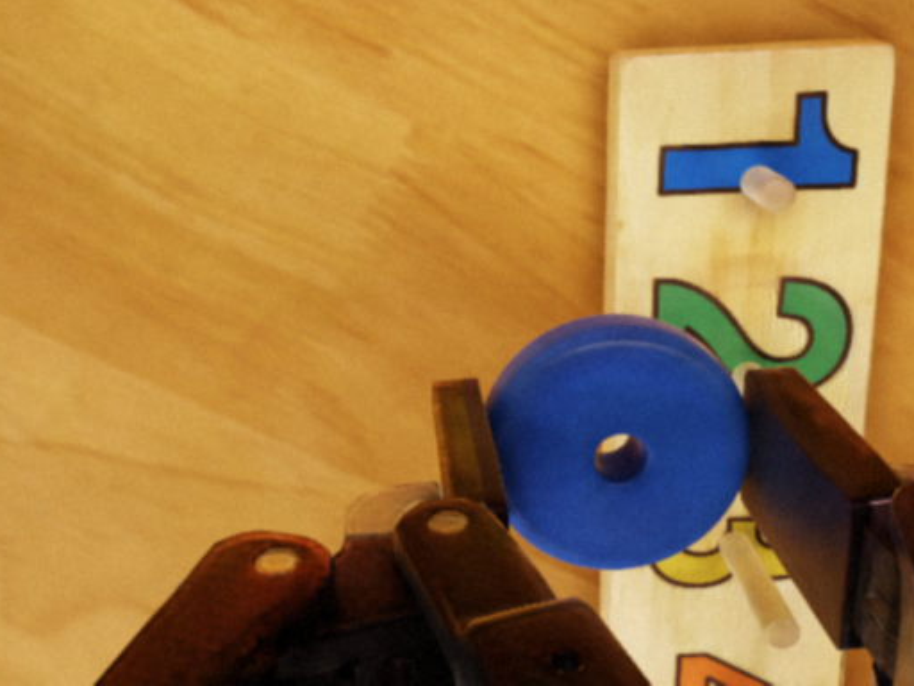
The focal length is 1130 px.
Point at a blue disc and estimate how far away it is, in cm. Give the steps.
Pixel: (654, 381)
Endpoints: (596, 314), (648, 564)
Size in the image = sqrt((648 - 596)**2 + (564 - 314)**2) = 255 px
Physical size ~ 3.8 cm
Depth = focal length * physical size / size in the image = 1130 * 3.8 / 255 = 16.8 cm
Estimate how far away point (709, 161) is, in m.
0.22
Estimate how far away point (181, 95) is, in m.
0.23
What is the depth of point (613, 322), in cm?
15.8
